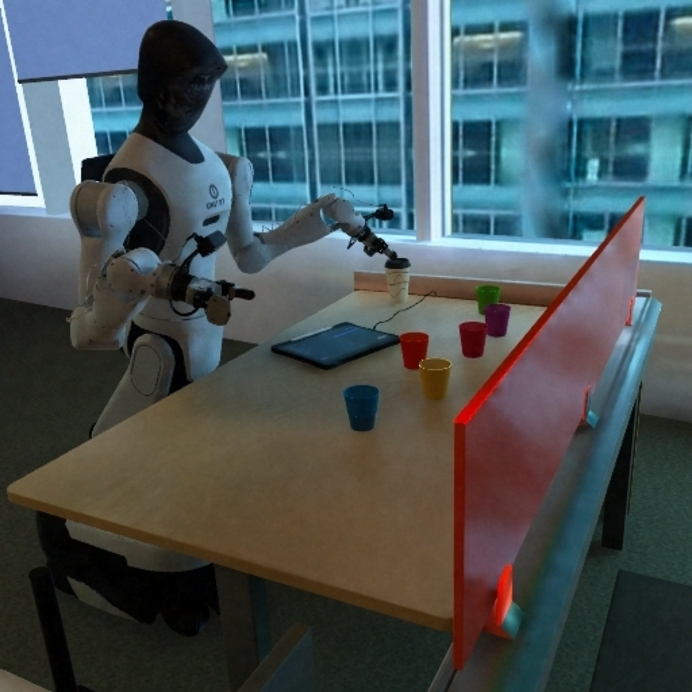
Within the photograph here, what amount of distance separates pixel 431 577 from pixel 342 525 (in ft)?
0.674

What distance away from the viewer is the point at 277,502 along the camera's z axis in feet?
4.357

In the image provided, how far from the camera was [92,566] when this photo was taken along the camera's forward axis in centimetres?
202.5

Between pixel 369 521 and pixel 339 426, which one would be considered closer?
pixel 369 521

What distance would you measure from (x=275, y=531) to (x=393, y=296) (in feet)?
4.602

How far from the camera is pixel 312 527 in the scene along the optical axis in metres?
1.244

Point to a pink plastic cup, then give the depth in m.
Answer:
(472, 339), 1.956 m

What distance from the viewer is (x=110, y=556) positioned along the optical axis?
198.5cm

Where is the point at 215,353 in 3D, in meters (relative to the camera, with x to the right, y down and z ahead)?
(-0.372, 0.021, 2.045)

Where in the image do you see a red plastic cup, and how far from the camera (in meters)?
(414, 346), 1.887 meters

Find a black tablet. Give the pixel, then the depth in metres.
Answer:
[323,349], 2.065 metres

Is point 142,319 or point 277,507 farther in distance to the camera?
point 142,319

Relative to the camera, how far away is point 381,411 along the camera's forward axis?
168.1cm

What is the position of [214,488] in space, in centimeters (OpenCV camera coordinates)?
(-25.5, 27.5, 138.5)

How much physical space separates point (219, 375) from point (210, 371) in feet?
0.344

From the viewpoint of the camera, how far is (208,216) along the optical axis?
181.8 centimetres

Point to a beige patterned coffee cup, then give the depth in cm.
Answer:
(396, 284), 249.4 cm

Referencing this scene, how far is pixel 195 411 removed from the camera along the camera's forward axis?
5.684ft

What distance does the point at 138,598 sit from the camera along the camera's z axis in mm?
1991

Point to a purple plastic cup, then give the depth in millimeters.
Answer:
(492, 311), 2100 millimeters

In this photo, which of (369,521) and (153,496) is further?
(153,496)

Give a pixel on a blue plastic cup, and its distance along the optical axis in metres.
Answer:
(365, 404), 1.553 metres

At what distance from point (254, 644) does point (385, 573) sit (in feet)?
1.335
